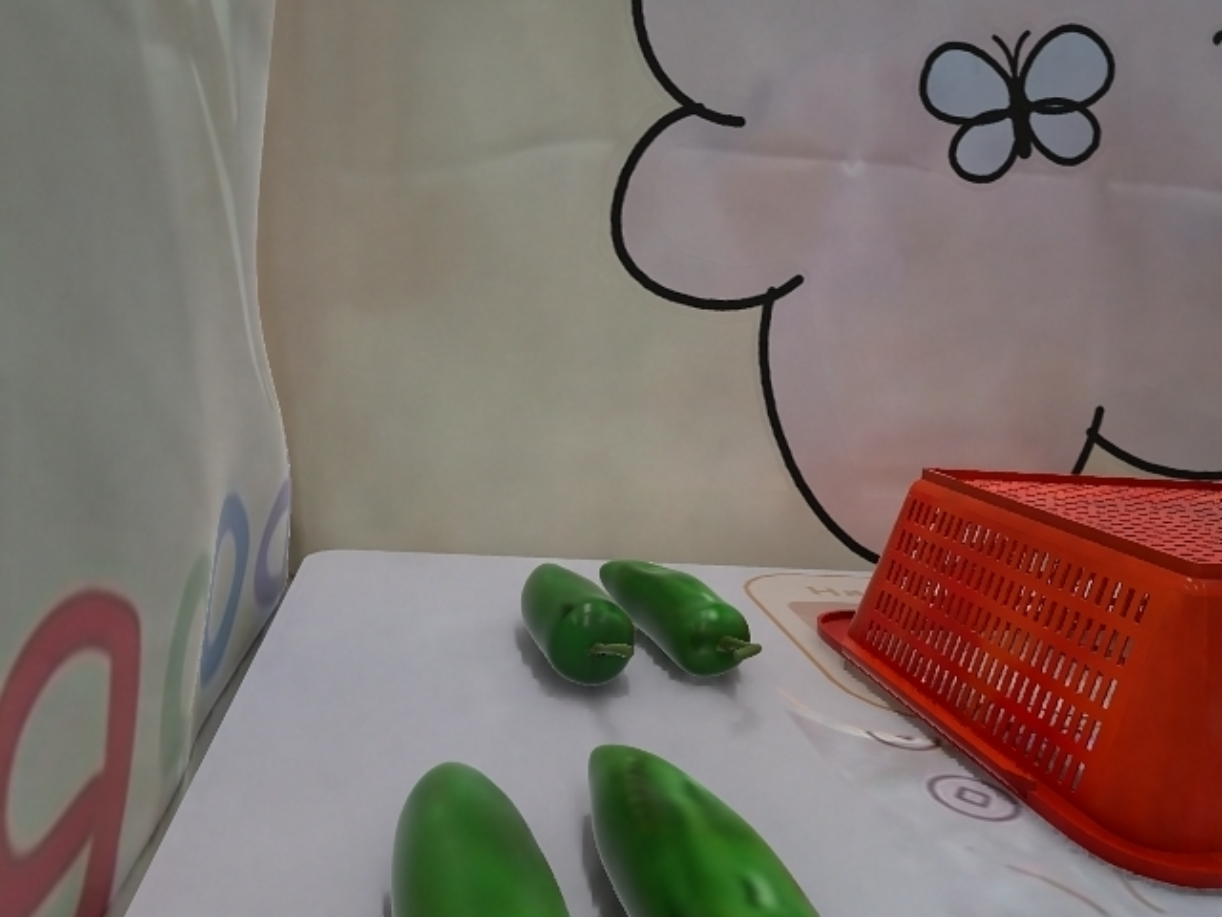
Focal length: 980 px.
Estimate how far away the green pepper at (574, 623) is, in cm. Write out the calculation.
Physical size ≈ 4.1 cm
Edges: (544, 654), (605, 593)
Size in the image = sqrt((605 - 544)^2 + (654 - 593)^2) = 86 px
Depth = focal length * physical size / size in the image = 980 * 4.1 / 86 = 46.7 cm
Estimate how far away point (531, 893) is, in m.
0.228
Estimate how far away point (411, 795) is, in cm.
28.2
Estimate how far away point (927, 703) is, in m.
0.433
